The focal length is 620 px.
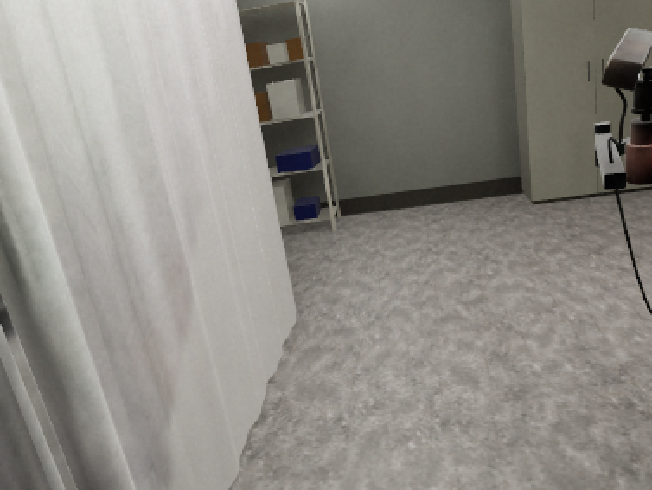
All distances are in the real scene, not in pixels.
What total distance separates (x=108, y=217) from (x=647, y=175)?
122.5cm

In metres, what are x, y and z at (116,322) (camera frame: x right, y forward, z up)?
(-0.515, 1.529, -0.194)

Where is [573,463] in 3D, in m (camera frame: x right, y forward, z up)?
(0.815, 1.971, -0.719)

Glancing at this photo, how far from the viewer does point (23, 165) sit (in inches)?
47.28

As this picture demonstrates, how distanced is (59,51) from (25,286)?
1.823ft

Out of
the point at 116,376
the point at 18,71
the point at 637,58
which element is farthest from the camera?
the point at 116,376

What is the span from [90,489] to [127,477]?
3.11 inches

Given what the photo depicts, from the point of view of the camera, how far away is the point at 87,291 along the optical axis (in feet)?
4.64

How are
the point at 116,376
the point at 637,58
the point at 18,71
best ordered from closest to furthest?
the point at 637,58 < the point at 18,71 < the point at 116,376

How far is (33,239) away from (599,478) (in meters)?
1.74

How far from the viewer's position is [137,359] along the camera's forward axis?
5.234ft

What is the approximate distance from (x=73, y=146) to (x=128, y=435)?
2.308 ft

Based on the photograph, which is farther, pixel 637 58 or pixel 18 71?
pixel 18 71

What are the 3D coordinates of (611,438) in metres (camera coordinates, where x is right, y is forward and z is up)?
(0.980, 2.052, -0.666)

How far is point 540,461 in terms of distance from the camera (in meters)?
2.01

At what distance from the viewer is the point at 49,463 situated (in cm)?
118.5

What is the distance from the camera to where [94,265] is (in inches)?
57.84

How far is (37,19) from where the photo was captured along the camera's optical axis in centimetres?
136.9

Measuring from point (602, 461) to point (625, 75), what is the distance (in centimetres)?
169.6

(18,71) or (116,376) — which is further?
(116,376)

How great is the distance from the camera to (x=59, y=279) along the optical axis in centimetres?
126.0

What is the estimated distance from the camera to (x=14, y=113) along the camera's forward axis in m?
1.26
